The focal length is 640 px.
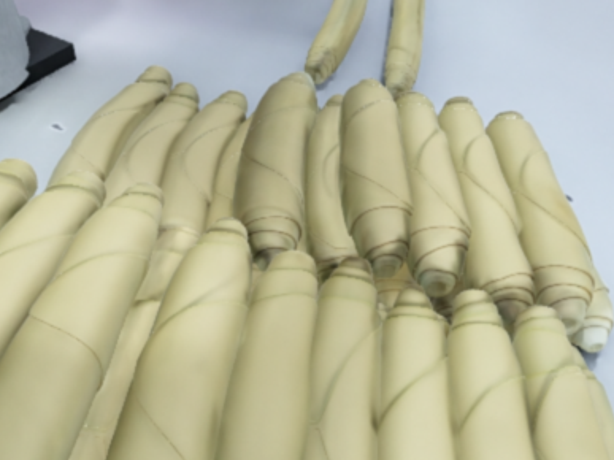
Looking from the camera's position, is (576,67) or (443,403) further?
(576,67)

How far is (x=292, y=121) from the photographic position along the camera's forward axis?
0.412m

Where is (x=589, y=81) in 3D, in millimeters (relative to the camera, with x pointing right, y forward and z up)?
(259, 577, 136)

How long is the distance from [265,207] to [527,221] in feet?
0.475

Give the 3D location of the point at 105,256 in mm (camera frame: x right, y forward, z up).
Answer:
(-86, 275, -11)

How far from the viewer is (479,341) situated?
290mm

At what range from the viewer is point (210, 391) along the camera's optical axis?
0.803 feet

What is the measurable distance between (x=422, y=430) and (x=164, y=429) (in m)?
0.100

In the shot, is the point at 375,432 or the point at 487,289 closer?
the point at 375,432

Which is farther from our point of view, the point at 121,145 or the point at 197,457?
the point at 121,145

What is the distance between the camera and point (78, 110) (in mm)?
489

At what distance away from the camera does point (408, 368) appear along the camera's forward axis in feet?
0.906

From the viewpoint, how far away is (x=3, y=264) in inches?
10.56

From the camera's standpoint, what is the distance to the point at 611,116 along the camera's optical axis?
0.536 meters

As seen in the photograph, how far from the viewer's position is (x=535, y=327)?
0.300m

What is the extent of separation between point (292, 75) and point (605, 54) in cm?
34.6

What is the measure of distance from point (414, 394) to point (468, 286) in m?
0.088
